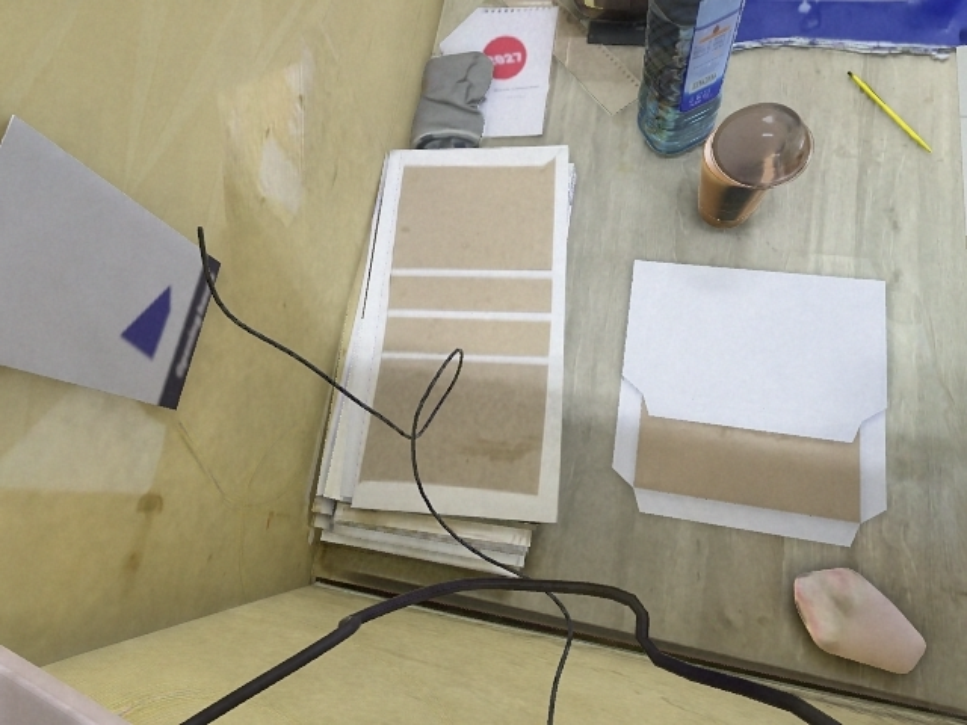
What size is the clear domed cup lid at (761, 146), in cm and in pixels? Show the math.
True span ≈ 8.0 cm
Endpoints: (742, 108), (781, 185)
Span in pixels = √((781 - 742)² + (185 - 108)²) = 86 px
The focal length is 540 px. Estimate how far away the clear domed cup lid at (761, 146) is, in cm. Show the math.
Depth = focal length × true span / span in pixels = 540 × 8.0 / 86 = 50.2 cm
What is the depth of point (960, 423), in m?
0.531
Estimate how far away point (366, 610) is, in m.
0.200
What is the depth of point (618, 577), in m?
0.539
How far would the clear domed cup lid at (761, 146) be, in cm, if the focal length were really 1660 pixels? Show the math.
Depth = focal length × true span / span in pixels = 1660 × 8.0 / 86 = 154.4 cm
